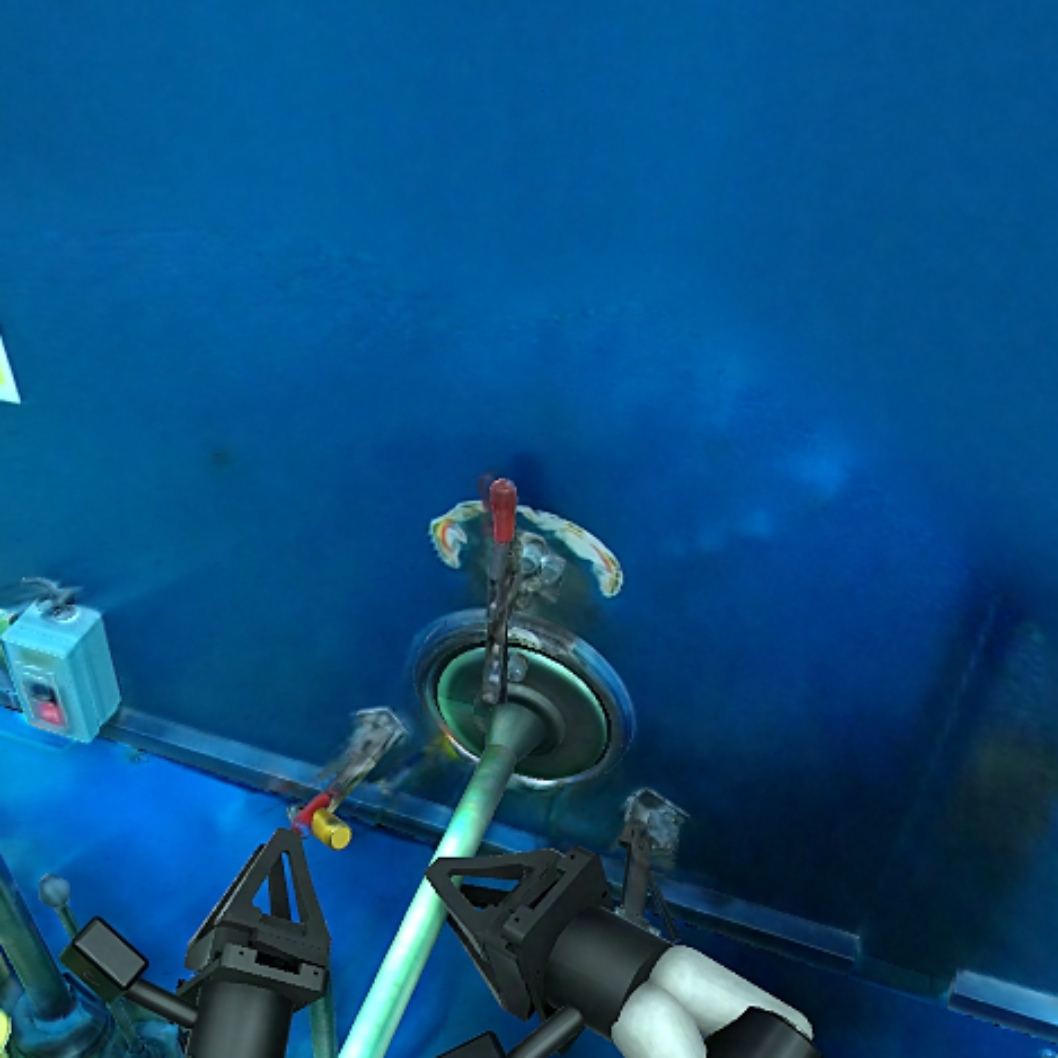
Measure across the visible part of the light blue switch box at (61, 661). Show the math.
Real span ≈ 13.2 cm
Opposite edges: (33, 577), (88, 742)
Apparent span = sqrt((88 - 33)^2 + (742 - 577)^2) = 174 px
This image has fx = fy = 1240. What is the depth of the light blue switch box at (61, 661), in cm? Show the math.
Distance = focal length * real span / apparent span = 1240 * 13.2 / 174 = 94.1 cm
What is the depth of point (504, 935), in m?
0.602
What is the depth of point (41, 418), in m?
0.806
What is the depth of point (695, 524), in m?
0.656
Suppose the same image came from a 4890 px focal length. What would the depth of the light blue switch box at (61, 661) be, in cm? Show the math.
Distance = focal length * real span / apparent span = 4890 * 13.2 / 174 = 371.0 cm
